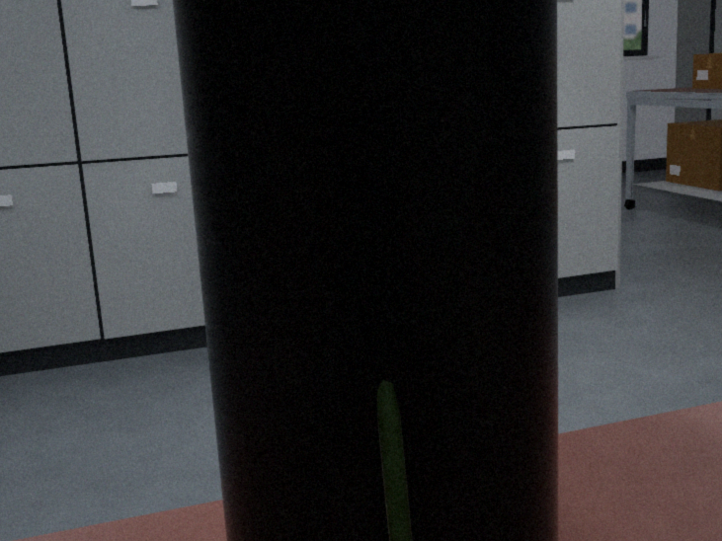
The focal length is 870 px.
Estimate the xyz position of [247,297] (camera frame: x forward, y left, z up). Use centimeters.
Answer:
(16.7, 2.2, -0.5)

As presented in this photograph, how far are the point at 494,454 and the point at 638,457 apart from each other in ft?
0.92

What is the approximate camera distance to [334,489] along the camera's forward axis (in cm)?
16.7

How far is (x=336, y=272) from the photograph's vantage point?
157 mm

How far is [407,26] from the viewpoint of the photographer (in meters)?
0.15

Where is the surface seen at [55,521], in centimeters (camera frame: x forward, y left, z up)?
(196.2, 67.2, -55.5)

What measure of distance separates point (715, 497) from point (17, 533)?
184.6 cm

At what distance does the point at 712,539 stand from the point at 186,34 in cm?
29.5

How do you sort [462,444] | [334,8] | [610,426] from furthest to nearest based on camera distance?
[610,426] → [462,444] → [334,8]

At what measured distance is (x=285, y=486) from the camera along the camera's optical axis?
0.17 meters

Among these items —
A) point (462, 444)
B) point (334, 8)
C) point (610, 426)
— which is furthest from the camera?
point (610, 426)

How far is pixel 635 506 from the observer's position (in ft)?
1.23

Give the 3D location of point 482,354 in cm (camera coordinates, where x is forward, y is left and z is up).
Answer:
(16.4, -2.3, -1.6)

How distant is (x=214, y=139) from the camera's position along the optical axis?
0.538 ft

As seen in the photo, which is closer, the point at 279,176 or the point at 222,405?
the point at 279,176

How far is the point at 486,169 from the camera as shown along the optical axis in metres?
0.16

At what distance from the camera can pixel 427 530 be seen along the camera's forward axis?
168mm

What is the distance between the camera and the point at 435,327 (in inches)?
6.26

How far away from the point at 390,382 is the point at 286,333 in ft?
0.07

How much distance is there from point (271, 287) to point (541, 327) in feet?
0.18

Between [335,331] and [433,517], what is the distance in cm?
4.2

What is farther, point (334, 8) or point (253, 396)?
point (253, 396)

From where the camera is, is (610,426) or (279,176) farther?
(610,426)
